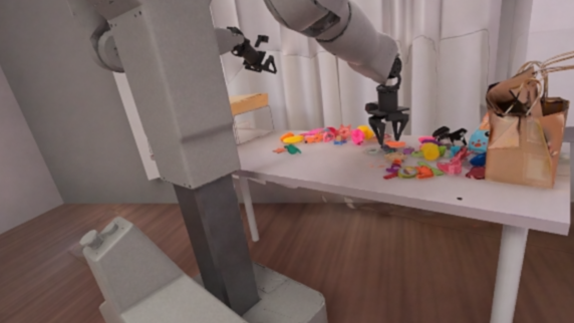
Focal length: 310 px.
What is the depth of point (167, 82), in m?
0.652
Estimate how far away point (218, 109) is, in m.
0.753
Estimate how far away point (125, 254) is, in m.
0.689
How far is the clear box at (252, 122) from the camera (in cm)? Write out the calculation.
Real size ~ 11.8 cm
Edge pixels: (249, 111), (257, 137)
Apparent size = sqrt((257 - 249)**2 + (137 - 111)**2) = 27 px
Distance from the camera = focal length * real size / apparent size = 310 * 11.8 / 27 = 135.5 cm
